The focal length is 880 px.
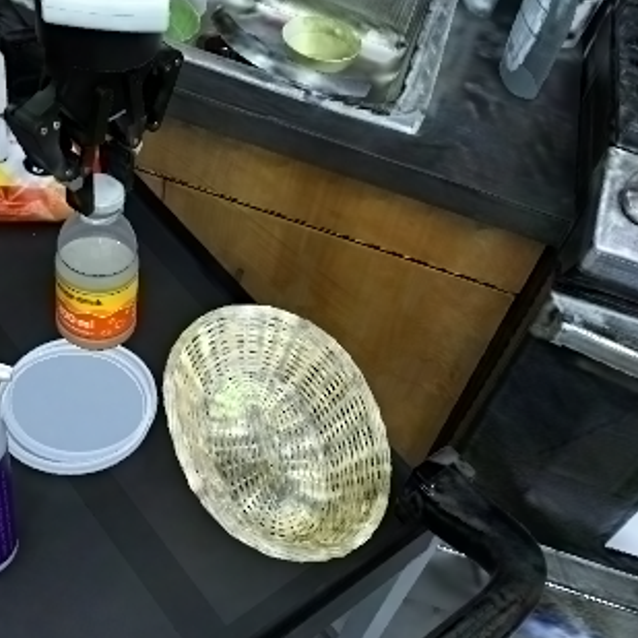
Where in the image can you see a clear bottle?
[541, 15]

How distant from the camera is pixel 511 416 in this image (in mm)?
1113

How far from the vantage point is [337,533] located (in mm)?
638

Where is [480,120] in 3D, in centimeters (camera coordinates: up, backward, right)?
(23.8, -105.4, 19.4)

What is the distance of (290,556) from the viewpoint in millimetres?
593

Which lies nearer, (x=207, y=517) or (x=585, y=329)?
(x=207, y=517)

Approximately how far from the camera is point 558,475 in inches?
46.25

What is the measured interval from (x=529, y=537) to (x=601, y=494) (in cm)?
64.5

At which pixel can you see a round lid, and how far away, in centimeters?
[67, 418], 67.9 centimeters

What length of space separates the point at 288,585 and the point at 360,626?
0.19 meters

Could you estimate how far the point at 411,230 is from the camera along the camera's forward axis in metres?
1.04

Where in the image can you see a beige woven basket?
(201, 469)

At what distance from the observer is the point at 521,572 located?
0.55 metres

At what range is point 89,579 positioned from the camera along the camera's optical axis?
611 millimetres

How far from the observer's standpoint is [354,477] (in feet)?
2.21

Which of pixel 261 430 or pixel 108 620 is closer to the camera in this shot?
pixel 108 620

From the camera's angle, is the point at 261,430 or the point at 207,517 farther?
the point at 261,430

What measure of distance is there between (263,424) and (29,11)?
0.58 meters

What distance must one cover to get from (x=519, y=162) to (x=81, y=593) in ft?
2.23

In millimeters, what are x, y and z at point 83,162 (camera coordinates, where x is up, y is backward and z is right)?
(102, -578, -153)
